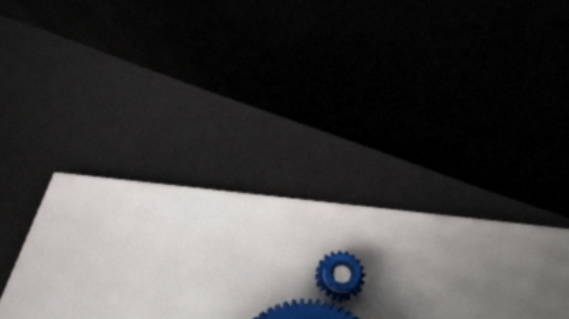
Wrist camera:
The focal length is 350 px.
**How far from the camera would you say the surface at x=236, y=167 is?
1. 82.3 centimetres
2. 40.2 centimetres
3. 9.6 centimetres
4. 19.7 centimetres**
4. 19.7 centimetres

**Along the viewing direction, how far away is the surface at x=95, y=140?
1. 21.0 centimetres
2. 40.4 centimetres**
1. 21.0 centimetres

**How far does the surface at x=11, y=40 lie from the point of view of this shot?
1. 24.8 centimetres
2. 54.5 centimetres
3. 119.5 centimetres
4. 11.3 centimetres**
1. 24.8 centimetres

